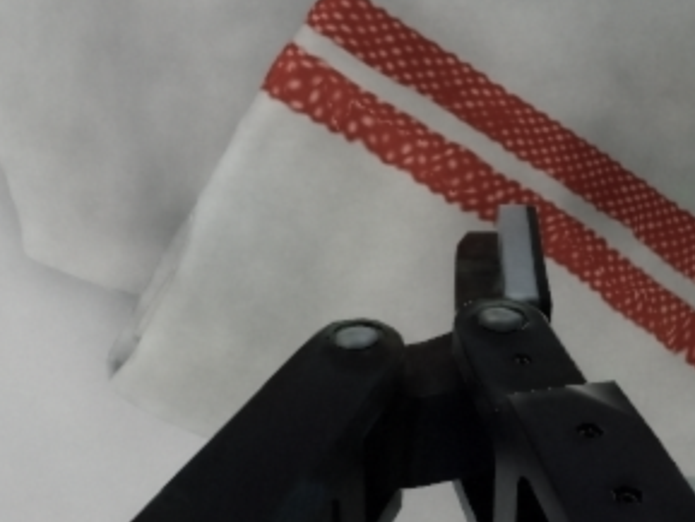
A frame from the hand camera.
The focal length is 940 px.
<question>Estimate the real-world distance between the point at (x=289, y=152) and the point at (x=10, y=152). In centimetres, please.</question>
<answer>approx 6.2 cm</answer>
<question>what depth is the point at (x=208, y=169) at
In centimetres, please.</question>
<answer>20.3 cm.</answer>
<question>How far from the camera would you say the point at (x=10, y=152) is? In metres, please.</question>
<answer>The camera is 0.196 m from the point at (x=10, y=152).</answer>
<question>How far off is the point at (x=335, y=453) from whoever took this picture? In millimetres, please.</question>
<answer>Somewhere near 100 mm.</answer>
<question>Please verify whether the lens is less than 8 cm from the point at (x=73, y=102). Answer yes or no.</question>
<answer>No.</answer>
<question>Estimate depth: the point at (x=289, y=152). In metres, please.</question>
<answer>Roughly 0.173 m.</answer>
